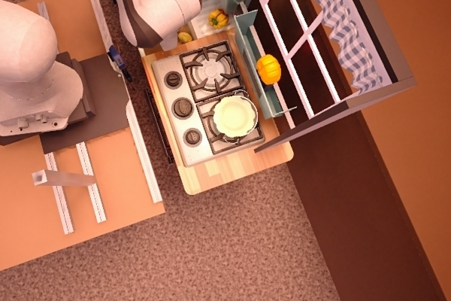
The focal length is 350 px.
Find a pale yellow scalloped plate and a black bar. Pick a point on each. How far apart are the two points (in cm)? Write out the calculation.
Pale yellow scalloped plate: pixel (233, 113), depth ≈ 83.4 cm
Black bar: pixel (158, 127), depth ≈ 97.1 cm
Offset across the image ≈ 19.2 cm
Depth offset = 97.1 - 83.4 = 13.7 cm
Distance = √(offset across the image² + depth offset²) = √(19.2² + 13.7²) = 23.6 cm
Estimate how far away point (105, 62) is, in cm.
92.2
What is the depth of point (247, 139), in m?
0.900
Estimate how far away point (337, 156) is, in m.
0.964
